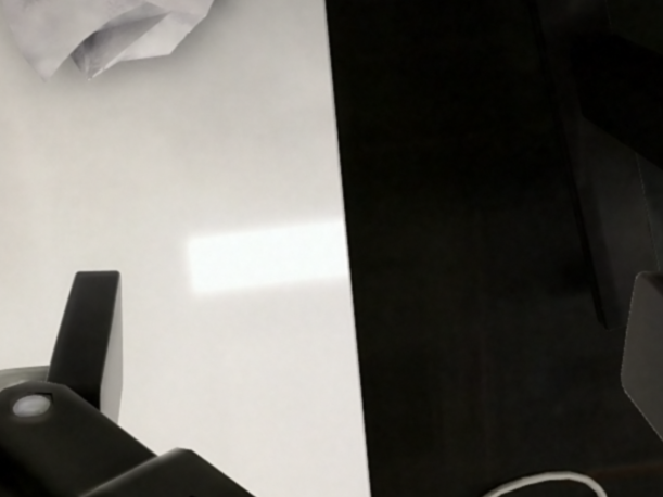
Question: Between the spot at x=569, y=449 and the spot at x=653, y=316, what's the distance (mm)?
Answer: 1255 mm.

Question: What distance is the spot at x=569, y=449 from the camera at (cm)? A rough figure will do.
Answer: 136 cm.

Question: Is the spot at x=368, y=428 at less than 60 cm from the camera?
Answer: No.

